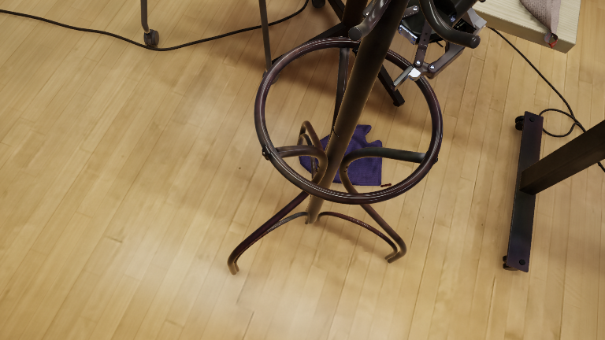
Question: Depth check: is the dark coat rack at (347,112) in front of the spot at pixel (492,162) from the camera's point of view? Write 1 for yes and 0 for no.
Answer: 1

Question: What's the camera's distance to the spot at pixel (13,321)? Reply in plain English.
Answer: It's roughly 3.6 feet from the lens.

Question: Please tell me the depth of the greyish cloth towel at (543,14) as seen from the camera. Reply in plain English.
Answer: 2.5 feet, roughly.

